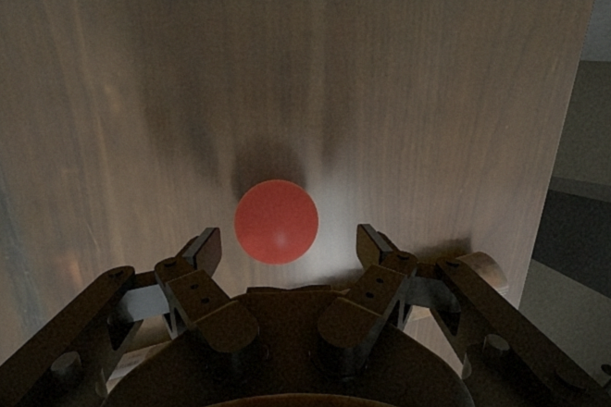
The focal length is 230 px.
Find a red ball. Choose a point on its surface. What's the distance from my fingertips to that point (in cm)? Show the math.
Where the fingertips would meet: pixel (289, 236), depth: about 15.4 cm
Red ball: pixel (269, 207), depth: about 14.8 cm
Ahead = object depth - fingertip depth = 14.8 - 15.4 = -0.6 cm
Right of the fingertips: about -1.2 cm
Down from the fingertips: about -1.9 cm
Distance = sqrt(ahead^2 + right^2 + down^2) = sqrt((-0.6)^2 + (-1.2)^2 + (-1.9)^2) = 2.3 cm
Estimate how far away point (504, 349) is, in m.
0.060
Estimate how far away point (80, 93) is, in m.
0.177
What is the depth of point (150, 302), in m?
0.095
